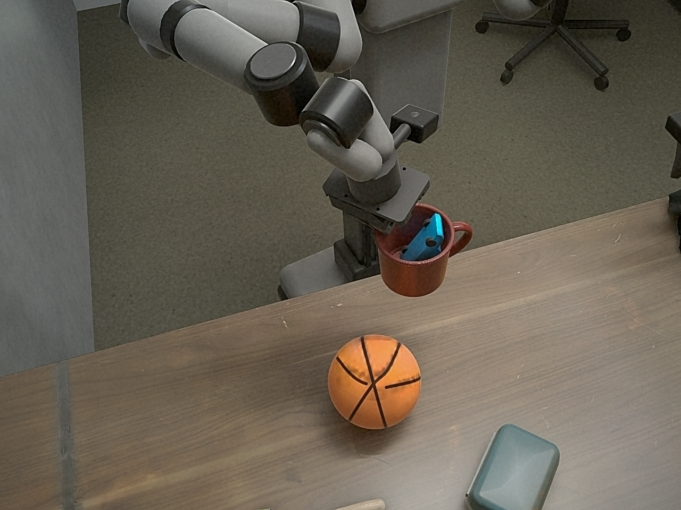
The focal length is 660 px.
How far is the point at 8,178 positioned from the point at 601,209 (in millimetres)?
1796

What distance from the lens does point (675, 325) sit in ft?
3.063

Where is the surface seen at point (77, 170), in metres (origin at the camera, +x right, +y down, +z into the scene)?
(-0.928, -0.298, 2.339)

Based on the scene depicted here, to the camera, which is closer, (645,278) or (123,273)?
(645,278)

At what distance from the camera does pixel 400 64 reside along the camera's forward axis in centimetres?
114.7

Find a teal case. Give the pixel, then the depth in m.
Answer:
[524,481], 0.757 m

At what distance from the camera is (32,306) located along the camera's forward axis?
1541mm

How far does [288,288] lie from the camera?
1.851 m

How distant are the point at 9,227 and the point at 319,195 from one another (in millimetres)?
1071

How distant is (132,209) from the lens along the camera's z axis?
7.662 feet

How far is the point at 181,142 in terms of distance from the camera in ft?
8.350

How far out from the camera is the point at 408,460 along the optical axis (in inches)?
32.65

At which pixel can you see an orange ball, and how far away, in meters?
[357, 391], 0.781 meters

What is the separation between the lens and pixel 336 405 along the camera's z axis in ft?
2.664

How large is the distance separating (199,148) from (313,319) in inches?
67.05

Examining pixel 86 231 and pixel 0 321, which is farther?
pixel 86 231

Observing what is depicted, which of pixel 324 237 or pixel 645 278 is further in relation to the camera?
pixel 324 237

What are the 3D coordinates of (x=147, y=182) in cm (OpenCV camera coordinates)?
(-70.3, -26.5, 241.6)

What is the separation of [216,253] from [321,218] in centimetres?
37.2
